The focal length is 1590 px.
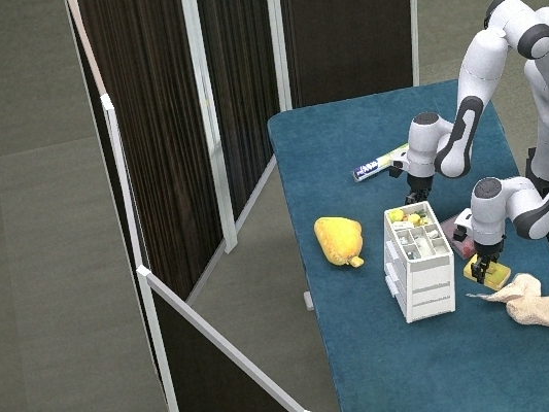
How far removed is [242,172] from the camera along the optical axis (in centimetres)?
560.7

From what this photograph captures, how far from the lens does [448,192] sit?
4764mm

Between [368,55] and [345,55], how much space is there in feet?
0.310

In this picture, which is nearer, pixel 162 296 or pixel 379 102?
pixel 162 296

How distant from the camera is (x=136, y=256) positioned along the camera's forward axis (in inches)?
131.74

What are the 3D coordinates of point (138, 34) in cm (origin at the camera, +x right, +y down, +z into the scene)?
(-39.0, -49.2, 457.9)

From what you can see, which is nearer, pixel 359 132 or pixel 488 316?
pixel 488 316

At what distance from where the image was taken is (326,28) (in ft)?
18.638

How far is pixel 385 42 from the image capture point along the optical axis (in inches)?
229.77

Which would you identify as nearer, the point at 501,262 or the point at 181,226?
the point at 501,262

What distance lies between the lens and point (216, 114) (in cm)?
524.2

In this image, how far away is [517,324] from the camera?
14.456 feet

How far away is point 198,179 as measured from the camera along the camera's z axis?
5256 mm

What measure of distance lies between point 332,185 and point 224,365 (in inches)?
65.04

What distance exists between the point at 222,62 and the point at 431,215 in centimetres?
111.9

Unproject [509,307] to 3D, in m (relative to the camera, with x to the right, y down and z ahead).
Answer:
(0.653, 0.282, 4.423)

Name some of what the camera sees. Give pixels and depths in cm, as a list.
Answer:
- yellow sponge block [492,283]: 424.4 cm
- beige cloth [518,307]: 439.5 cm
- white drawer organizer [410,286]: 434.0 cm
- yellow plush toy [341,231]: 458.3 cm

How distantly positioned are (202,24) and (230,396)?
190.2 centimetres
